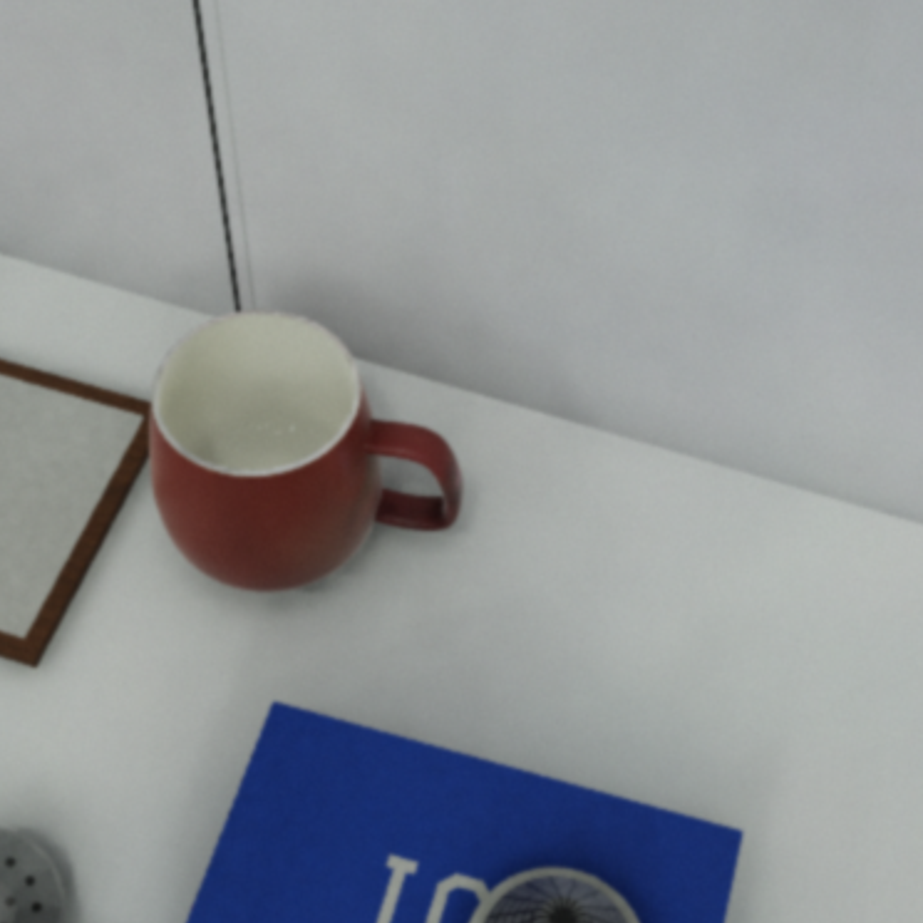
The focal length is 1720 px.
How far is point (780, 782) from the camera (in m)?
0.658
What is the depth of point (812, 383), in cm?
68.1
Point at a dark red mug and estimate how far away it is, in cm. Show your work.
Position in the image: (269, 435)
Endpoints: (236, 313), (341, 567)
Size in the image = √((341 − 236)² + (567 − 313)²) = 275 px
Real size ≈ 10.9 cm
Depth = focal length × real size / size in the image = 1720 × 10.9 / 275 = 68.2 cm
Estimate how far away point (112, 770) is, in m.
0.655
